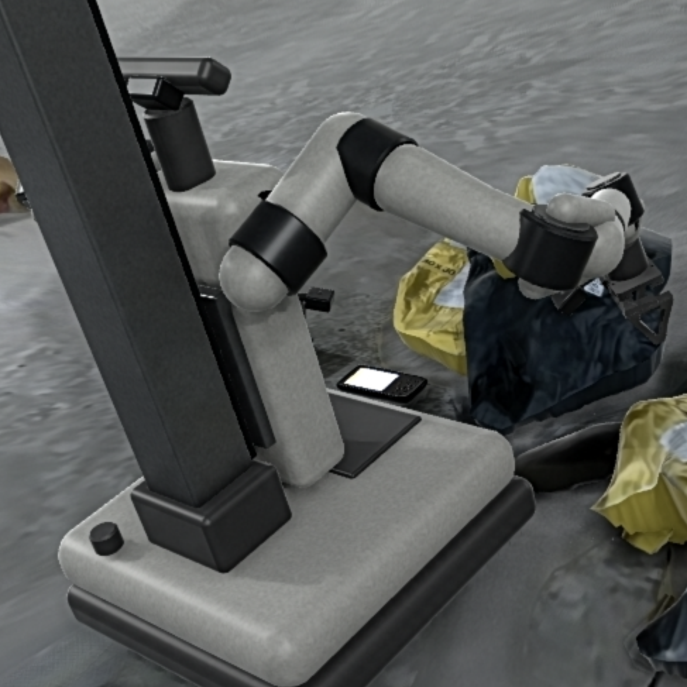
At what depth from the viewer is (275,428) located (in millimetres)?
1499

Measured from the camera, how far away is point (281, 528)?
151.7 centimetres

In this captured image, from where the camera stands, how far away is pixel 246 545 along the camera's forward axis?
1.48m

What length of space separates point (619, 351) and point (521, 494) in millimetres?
398

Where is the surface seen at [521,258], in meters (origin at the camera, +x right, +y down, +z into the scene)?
(0.184, -0.087, 1.244)

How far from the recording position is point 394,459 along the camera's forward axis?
1.59 m

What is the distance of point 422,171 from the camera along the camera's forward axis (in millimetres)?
1286

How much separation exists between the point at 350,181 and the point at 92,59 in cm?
29.7

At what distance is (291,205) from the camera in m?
1.31

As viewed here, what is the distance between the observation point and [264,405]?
1488mm

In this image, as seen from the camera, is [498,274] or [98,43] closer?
[98,43]

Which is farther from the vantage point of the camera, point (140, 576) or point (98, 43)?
point (140, 576)

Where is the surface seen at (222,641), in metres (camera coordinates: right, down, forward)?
(-0.143, 0.350, 1.398)

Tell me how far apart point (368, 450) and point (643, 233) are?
31.22 inches

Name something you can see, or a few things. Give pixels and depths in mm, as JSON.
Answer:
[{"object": "black handheld scanner", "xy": [368, 384], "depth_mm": 2120}]

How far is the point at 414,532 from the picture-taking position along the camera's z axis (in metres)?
1.47

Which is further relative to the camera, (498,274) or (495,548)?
(498,274)

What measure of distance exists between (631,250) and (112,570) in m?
0.80
